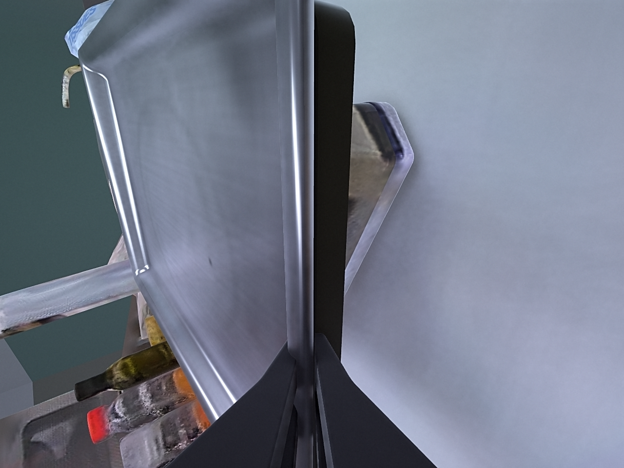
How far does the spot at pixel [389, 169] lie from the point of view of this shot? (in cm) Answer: About 15.9 cm.
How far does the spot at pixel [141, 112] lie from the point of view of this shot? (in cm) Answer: About 22.5 cm.
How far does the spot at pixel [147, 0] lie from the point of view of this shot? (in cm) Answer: About 11.4 cm.
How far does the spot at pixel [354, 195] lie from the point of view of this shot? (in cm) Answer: About 16.3 cm.
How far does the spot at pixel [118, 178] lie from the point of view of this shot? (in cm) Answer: About 32.9 cm.
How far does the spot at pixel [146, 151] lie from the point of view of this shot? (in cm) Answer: About 24.4 cm.
